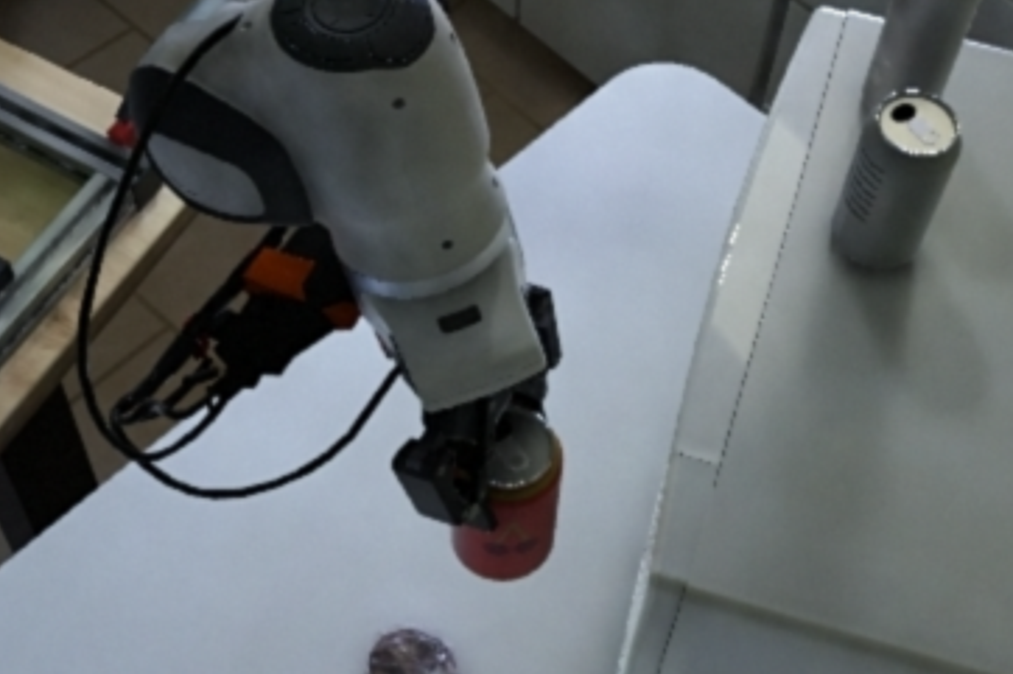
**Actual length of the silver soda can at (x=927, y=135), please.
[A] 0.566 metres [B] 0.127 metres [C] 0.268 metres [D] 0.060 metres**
[B] 0.127 metres

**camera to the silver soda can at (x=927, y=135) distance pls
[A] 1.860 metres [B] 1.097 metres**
[B] 1.097 metres

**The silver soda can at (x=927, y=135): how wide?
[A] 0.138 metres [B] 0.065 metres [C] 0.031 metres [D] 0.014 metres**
[B] 0.065 metres

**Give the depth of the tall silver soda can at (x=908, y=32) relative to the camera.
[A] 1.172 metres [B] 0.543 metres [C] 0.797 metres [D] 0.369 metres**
[A] 1.172 metres

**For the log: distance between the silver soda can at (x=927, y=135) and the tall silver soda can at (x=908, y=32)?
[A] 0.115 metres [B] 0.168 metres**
[A] 0.115 metres

